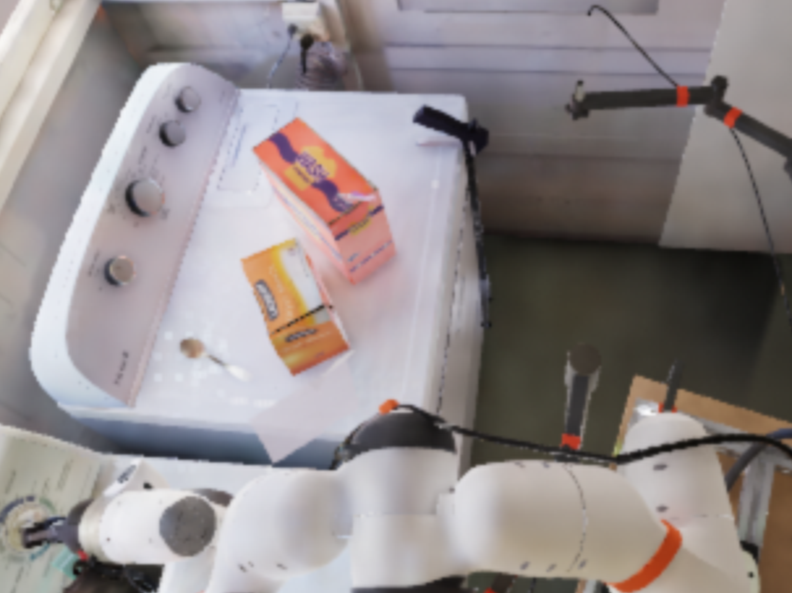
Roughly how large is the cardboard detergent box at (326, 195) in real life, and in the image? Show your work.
True size ≈ 30.6 cm
Endpoints: (271, 136), (387, 260)
Size in pixels = √((387 - 271)² + (260 - 136)²) = 170 px
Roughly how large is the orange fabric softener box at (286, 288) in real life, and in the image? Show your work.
True size ≈ 21.3 cm
Endpoints: (269, 248), (318, 362)
Size in pixels = √((318 - 269)² + (362 - 248)²) = 124 px
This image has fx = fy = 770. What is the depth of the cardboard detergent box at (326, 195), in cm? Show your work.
Distance = focal length × true size / size in pixels = 770 × 30.6 / 170 = 138.6 cm
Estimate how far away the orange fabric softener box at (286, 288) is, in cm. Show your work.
Distance = focal length × true size / size in pixels = 770 × 21.3 / 124 = 132.3 cm
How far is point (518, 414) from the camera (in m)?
2.19
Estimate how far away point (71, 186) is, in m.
1.70
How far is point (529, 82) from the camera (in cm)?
185.1
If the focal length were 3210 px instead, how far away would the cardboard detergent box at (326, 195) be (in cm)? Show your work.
Distance = focal length × true size / size in pixels = 3210 × 30.6 / 170 = 577.8 cm
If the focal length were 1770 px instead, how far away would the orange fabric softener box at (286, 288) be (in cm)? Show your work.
Distance = focal length × true size / size in pixels = 1770 × 21.3 / 124 = 304.0 cm
